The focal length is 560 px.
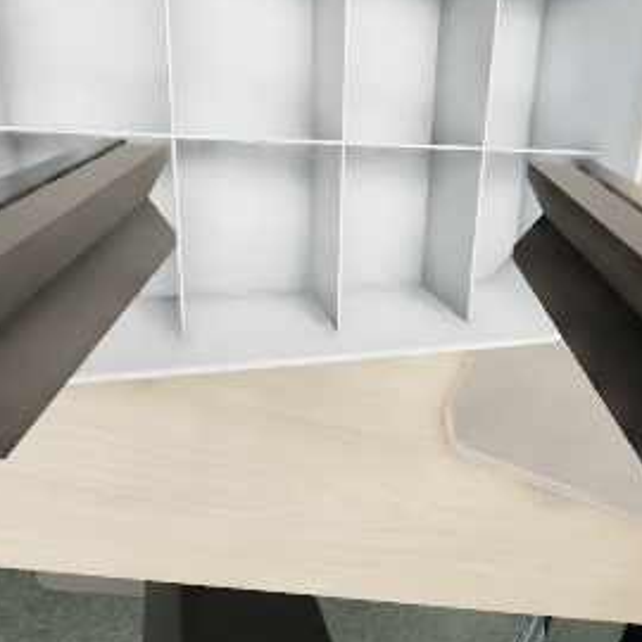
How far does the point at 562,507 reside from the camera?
0.379 metres

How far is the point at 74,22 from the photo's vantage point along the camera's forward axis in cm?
22.5

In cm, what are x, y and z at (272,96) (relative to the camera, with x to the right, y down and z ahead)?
(-1.9, -10.0, 25.0)

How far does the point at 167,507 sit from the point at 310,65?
23.0cm

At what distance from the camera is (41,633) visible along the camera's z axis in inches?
38.54

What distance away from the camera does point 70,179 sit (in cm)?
8.2

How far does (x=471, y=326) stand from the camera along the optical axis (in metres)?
0.246

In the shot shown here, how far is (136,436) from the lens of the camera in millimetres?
287

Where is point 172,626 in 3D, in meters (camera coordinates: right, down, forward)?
(-0.144, 0.310, 0.590)

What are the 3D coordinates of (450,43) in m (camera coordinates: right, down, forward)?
(0.061, -0.125, 0.247)

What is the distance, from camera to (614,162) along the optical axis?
23.4cm

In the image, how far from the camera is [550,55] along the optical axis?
0.264m

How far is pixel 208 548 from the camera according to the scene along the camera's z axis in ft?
1.036
